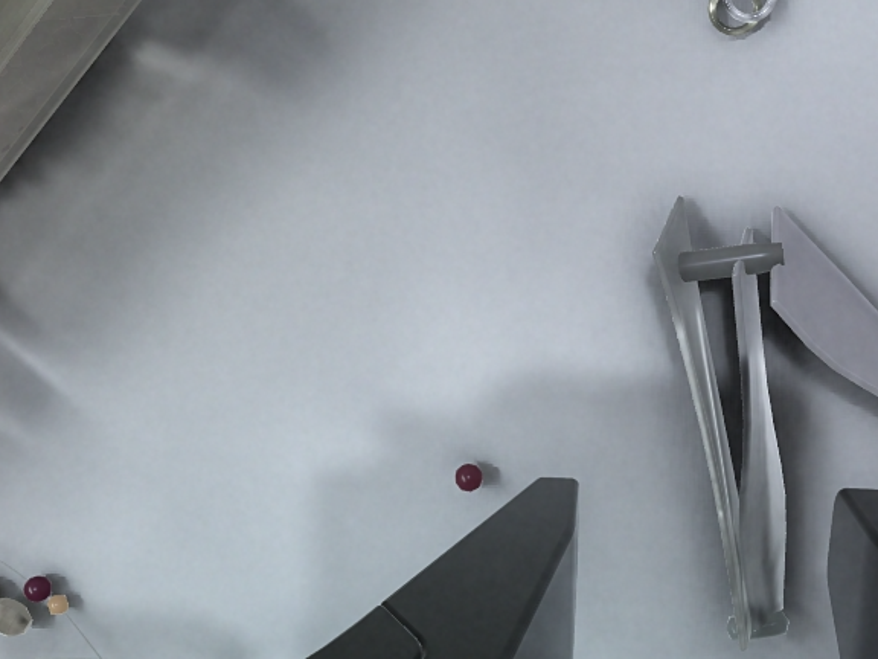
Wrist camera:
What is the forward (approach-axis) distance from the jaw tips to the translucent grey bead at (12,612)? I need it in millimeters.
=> 43 mm
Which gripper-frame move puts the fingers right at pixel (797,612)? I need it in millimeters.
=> right: 18 mm, down: 36 mm, forward: 41 mm
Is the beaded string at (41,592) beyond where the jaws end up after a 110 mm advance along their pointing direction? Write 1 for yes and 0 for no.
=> 0
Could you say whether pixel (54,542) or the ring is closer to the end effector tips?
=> the ring
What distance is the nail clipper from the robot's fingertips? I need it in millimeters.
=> 43 mm
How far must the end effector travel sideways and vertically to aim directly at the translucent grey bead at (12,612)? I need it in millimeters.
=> left: 99 mm, down: 41 mm
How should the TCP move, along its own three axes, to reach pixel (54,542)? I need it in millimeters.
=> left: 93 mm, down: 31 mm, forward: 47 mm
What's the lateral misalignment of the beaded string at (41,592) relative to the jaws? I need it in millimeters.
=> left: 94 mm
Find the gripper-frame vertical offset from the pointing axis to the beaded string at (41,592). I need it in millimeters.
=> down: 37 mm
